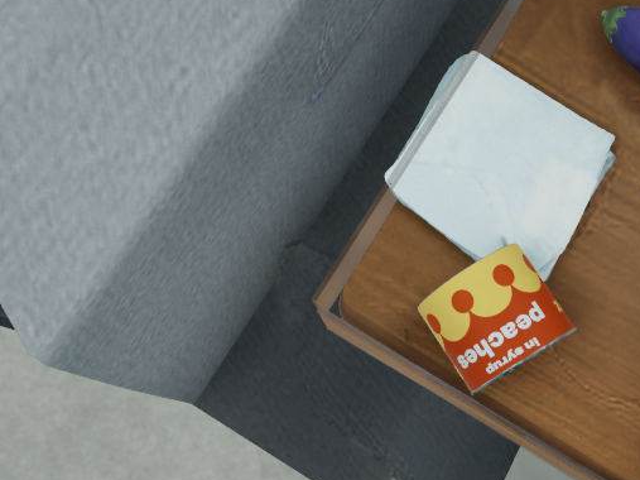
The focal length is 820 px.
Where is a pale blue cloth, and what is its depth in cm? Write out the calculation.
Location: (497, 153)
Edge pixels: (460, 249), (552, 99)
Span in the image = sqrt((552 - 460)^2 + (249 - 99)^2) = 176 px
Real span: about 10.9 cm
Distance from the camera = focal length * real span / span in the image = 820 * 10.9 / 176 = 50.8 cm
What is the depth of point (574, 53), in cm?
51.3
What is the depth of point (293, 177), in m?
0.584
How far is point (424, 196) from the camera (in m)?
0.487
